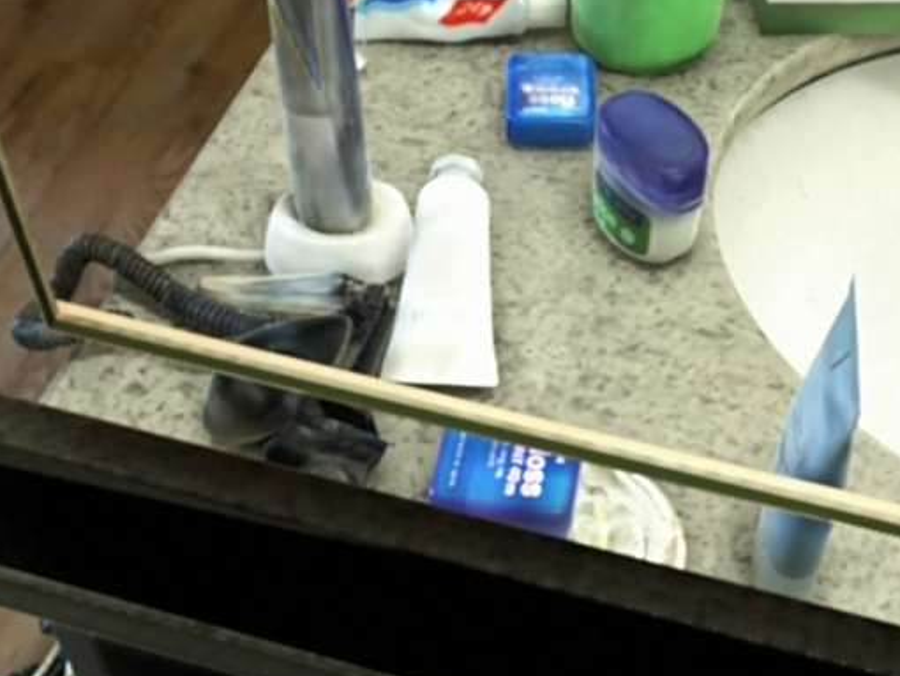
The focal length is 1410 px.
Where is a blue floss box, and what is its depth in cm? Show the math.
Location: (558, 97)
Endpoints: (506, 98), (596, 98)
Apparent size = 596 - 506 = 90 px
Physical size: about 4.0 cm
Depth = focal length * physical size / apparent size = 1410 * 4.0 / 90 = 62.7 cm
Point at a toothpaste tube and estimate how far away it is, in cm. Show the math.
Location: (449, 16)
Endpoints: (354, 1), (527, 5)
Apparent size = sqrt((527 - 354)^2 + (5 - 1)^2) = 173 px
Physical size: about 8.3 cm
Depth = focal length * physical size / apparent size = 1410 * 8.3 / 173 = 67.6 cm
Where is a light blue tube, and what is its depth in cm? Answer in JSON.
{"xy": [800, 452], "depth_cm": 43.3}
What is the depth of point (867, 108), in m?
0.74
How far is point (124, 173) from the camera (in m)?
1.89
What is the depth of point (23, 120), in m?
1.95
